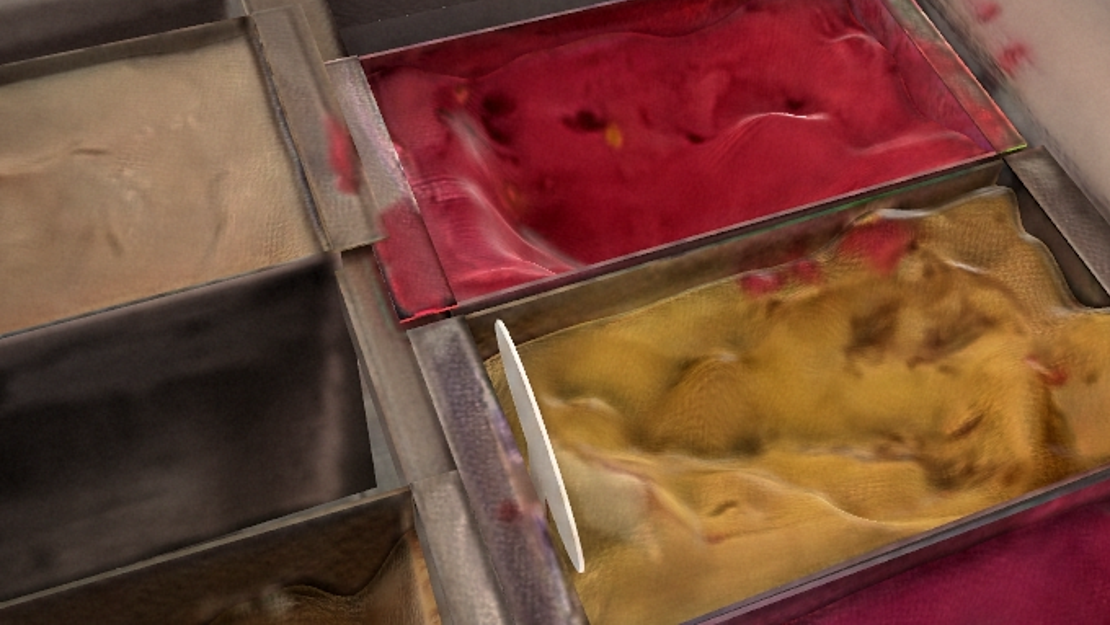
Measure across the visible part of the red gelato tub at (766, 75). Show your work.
Actual span ≈ 22.1 cm
Edges: (374, 194), (949, 45)
Span in the image = √((949 - 374)² + (194 - 45)²) = 594 px
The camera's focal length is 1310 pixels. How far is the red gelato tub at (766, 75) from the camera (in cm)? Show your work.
Depth = focal length · actual span / span in the image = 1310 · 22.1 / 594 = 48.7 cm
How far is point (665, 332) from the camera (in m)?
0.432
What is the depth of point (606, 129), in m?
0.517
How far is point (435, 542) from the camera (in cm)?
35.9
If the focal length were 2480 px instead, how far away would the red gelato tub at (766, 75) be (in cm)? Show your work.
Depth = focal length · actual span / span in the image = 2480 · 22.1 / 594 = 92.3 cm
